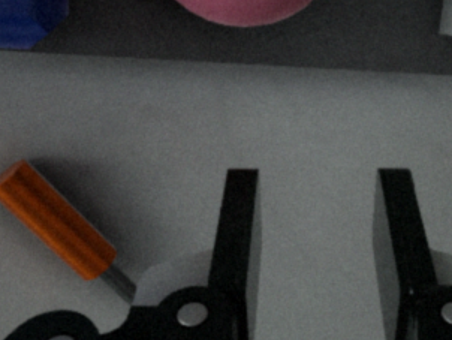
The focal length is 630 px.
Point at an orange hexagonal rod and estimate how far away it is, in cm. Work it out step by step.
Pixel: (50, 217)
Edge pixels: (54, 251), (85, 218)
Size in pixels = √((85 - 54)² + (251 - 218)²) = 45 px
True size ≈ 1.4 cm
Depth = focal length × true size / size in pixels = 630 × 1.4 / 45 = 19.6 cm
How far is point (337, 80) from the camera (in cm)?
23.0
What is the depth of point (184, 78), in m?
0.209
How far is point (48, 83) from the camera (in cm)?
19.4
